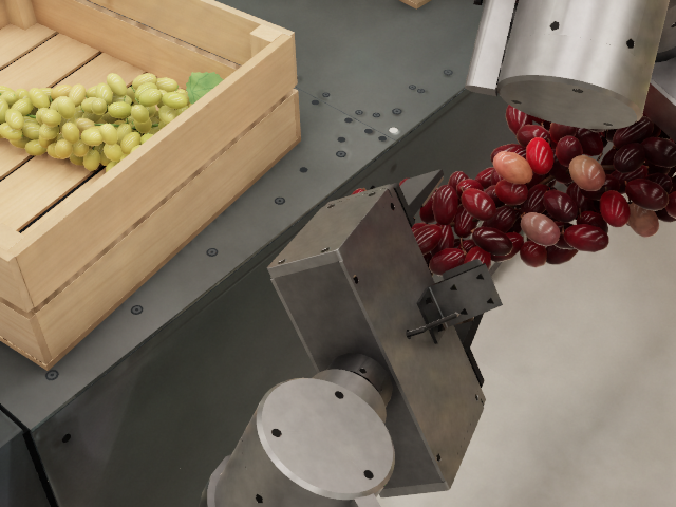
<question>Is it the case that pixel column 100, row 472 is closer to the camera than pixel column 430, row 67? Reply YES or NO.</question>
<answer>YES</answer>
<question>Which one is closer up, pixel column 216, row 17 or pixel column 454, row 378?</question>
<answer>Pixel column 454, row 378 sits closer.</answer>
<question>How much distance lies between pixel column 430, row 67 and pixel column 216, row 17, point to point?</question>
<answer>Best guess: 11.3 in.</answer>
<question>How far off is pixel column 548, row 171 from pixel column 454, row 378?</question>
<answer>6.0 in or so.</answer>
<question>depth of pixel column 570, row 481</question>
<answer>The camera is 52.2 in from pixel column 570, row 481.</answer>
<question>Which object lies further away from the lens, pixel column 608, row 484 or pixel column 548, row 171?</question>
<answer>Pixel column 608, row 484.</answer>
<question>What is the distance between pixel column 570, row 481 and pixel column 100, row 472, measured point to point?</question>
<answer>About 26.6 in, straight-line.</answer>
